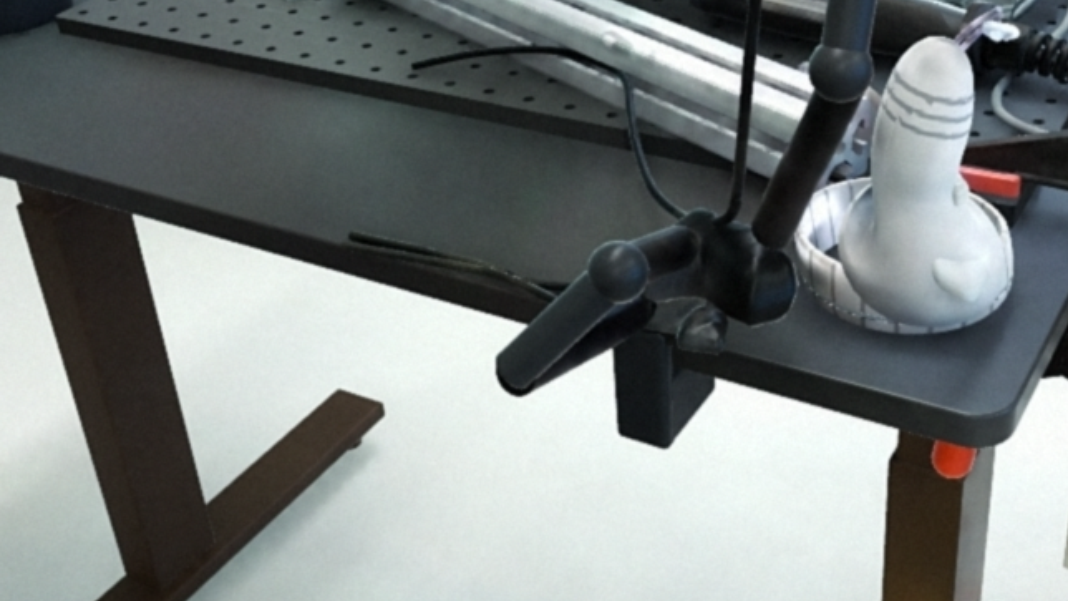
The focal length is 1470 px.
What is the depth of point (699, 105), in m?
0.735
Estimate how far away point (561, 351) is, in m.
0.517
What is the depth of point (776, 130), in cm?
67.8
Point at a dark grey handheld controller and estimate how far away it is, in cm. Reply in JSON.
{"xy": [956, 0], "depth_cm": 81.5}
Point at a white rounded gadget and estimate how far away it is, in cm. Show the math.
Location: (954, 261)
Endpoints: (897, 63), (906, 333)
Span in pixels = √((906 − 897)² + (333 − 63)²) = 270 px
Physical span ≈ 11.3 cm
Distance = focal length × physical span / span in pixels = 1470 × 11.3 / 270 = 61.5 cm
